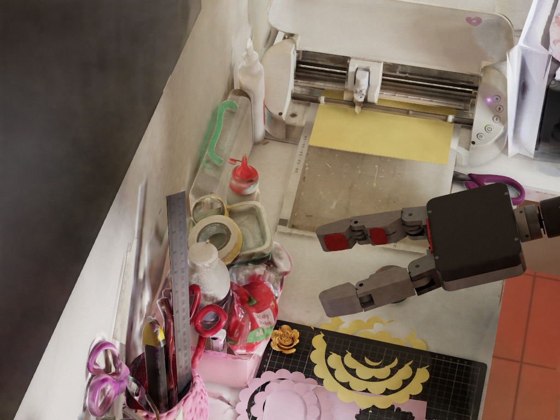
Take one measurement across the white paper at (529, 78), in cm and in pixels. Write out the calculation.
Real size ≈ 6.1 cm
Opposite edges: (507, 76), (547, 80)
Apparent size = √((547 - 507)² + (80 - 76)²) = 40 px
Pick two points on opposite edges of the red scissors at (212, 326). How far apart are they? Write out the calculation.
Real size ≈ 4.0 cm
Opposite edges: (193, 327), (223, 326)
Apparent size = √((223 - 193)² + (327 - 326)²) = 30 px
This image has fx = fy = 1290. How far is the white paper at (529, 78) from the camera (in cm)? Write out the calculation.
Distance from the camera = focal length · real size / apparent size = 1290 · 6.1 / 40 = 196.7 cm
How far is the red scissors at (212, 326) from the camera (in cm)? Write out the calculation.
Distance from the camera = focal length · real size / apparent size = 1290 · 4.0 / 30 = 172.0 cm
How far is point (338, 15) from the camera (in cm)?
202.8
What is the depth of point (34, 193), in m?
1.217
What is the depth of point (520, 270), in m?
1.665
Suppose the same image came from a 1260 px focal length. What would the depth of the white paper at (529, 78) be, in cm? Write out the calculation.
Distance from the camera = focal length · real size / apparent size = 1260 · 6.1 / 40 = 192.2 cm
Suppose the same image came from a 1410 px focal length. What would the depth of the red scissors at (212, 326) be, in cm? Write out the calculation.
Distance from the camera = focal length · real size / apparent size = 1410 · 4.0 / 30 = 188.0 cm
